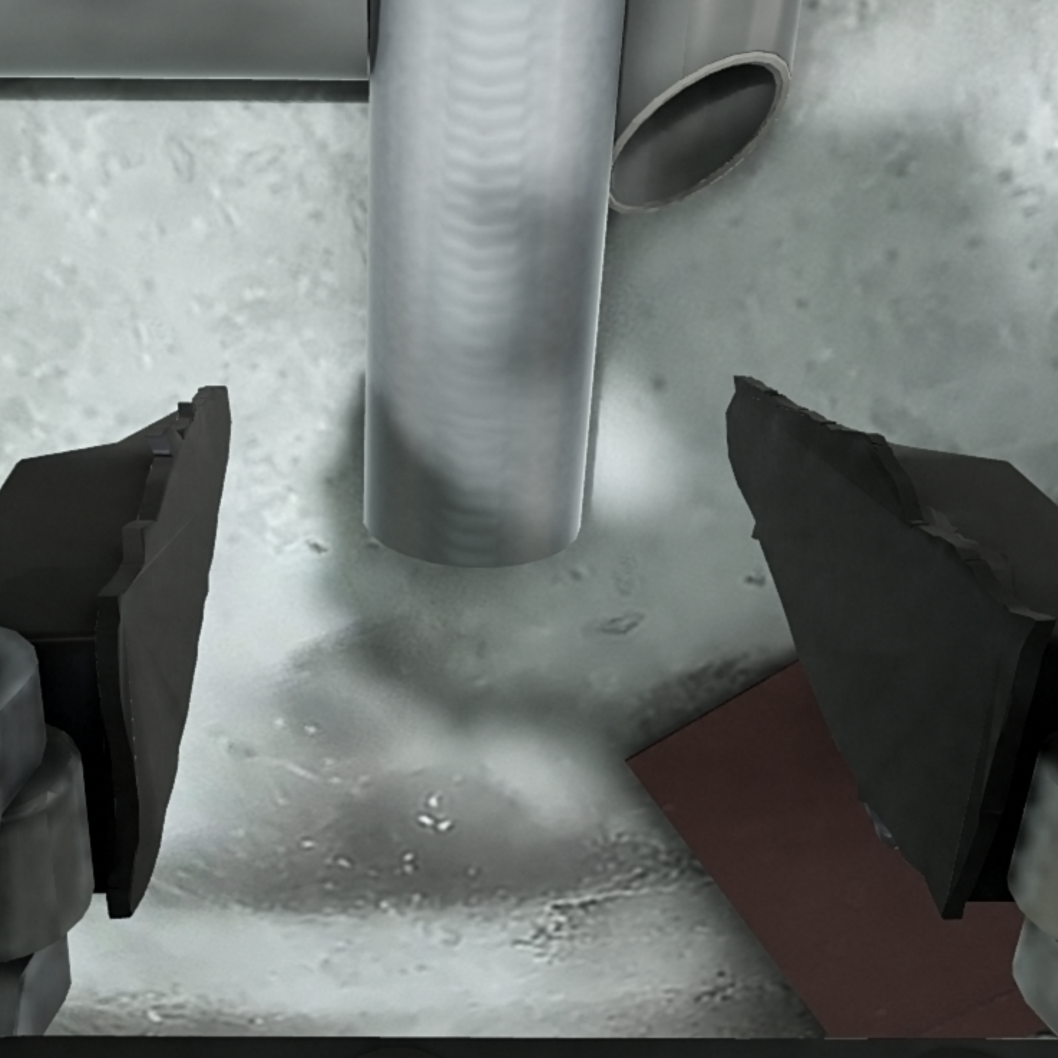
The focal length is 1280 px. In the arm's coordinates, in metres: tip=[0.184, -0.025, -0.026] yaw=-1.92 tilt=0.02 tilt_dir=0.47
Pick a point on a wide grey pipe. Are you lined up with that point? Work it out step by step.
Wide grey pipe: pixel (468, 175)
Where the gripper would land: (464, 335)
Gap right in the picture ≈ -0.001 m
Gap up in the picture ≈ 0.019 m
Picture right, in the arm's axes = (cos(yaw), sin(yaw)) = (cos(-1.92), sin(-1.92)) = (-0.342, -0.940)
Picture up, in the arm's axes = (-sin(yaw), cos(yaw)) = (0.940, -0.342)
Move = gap right · picture right + gap up · picture up = -0.001 · (-0.342, -0.940) + 0.019 · (0.940, -0.342) = (0.018, -0.006) m
New position = tip + move = (0.184, -0.025) + (0.018, -0.006) = (0.202, -0.031) m
Distance to move = √(0.018² + (-0.006)²) = 0.019 m
Lined up (within 0.02 m)? 0.019 < 0.02, so yes
